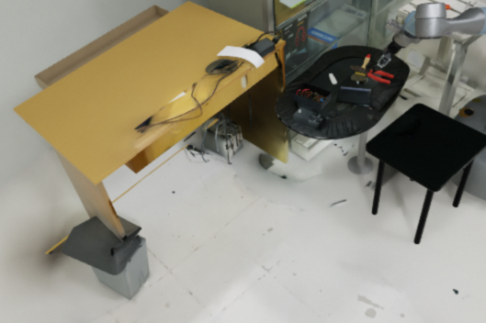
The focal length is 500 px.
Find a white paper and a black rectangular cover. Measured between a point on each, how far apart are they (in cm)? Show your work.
White paper: pixel (254, 61), depth ≈ 198.2 cm
Black rectangular cover: pixel (356, 99), depth ≈ 217.2 cm
Offset in the image plane ≈ 48.6 cm
Depth offset = 217.2 - 198.2 = 19.0 cm
Distance = sqrt(offset in the image plane^2 + depth offset^2) = sqrt(48.6^2 + 19.0^2) = 52.2 cm
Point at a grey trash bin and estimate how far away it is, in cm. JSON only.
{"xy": [123, 284], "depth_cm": 210.4}
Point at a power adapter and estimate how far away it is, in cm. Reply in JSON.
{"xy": [263, 49], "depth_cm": 200.7}
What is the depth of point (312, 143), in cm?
255.4
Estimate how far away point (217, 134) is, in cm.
259.9
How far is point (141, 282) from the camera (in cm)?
219.9
